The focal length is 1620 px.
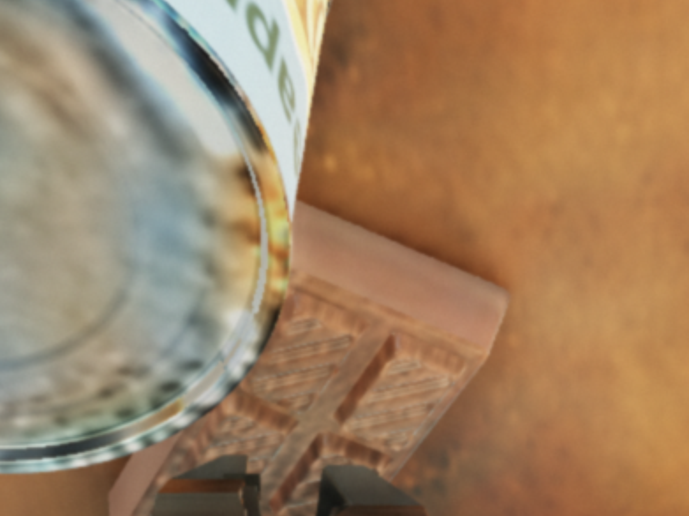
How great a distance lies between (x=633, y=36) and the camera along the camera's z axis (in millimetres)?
182

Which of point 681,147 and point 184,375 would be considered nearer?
point 184,375

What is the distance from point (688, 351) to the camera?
0.694 ft

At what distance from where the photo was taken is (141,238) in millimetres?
140

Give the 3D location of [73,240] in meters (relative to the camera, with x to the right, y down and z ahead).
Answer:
(-0.024, -0.002, 0.141)

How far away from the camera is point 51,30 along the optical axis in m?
0.127

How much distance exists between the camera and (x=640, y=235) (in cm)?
20.0

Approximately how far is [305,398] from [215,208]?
7.1 cm

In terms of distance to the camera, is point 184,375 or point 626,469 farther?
point 626,469

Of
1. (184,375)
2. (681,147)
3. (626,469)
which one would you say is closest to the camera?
(184,375)

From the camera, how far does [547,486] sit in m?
0.231

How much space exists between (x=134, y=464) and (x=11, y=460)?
72mm

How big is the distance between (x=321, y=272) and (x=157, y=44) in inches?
2.80

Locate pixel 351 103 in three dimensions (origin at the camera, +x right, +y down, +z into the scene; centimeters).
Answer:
(0.1, -1.8, 19.1)

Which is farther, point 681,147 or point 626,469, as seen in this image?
point 626,469

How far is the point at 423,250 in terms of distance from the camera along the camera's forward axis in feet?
0.670

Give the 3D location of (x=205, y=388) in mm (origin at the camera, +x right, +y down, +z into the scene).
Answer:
(-13, 12, 150)

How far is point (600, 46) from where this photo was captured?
0.183m

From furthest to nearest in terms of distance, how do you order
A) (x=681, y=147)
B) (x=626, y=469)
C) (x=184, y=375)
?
(x=626, y=469), (x=681, y=147), (x=184, y=375)

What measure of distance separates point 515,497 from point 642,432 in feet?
0.073

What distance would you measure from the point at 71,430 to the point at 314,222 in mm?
52

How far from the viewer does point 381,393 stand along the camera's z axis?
202mm

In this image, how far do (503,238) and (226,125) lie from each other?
0.253 ft
